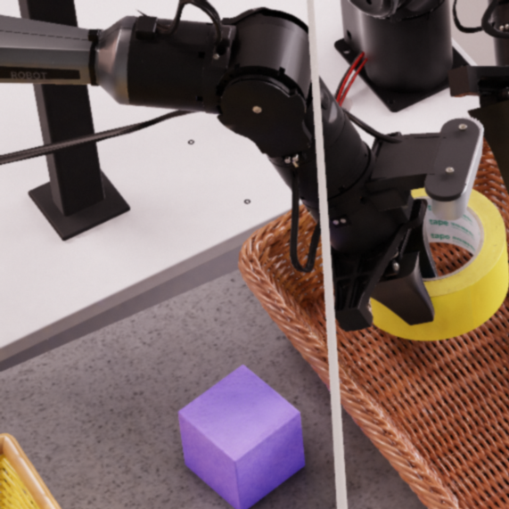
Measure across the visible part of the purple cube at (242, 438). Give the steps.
Real span ≈ 8.3 cm
Endpoints: (206, 391), (278, 485)
Span in the image = √((278 - 206)² + (485 - 391)²) = 118 px
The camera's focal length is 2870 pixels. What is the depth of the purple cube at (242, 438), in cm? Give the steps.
Distance = focal length × real span / span in the image = 2870 × 8.3 / 118 = 201.9 cm
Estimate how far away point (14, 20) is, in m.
1.827
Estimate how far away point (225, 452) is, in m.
1.903
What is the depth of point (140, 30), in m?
1.796
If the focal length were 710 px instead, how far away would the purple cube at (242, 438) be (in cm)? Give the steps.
Distance = focal length × real span / span in the image = 710 × 8.3 / 118 = 49.9 cm
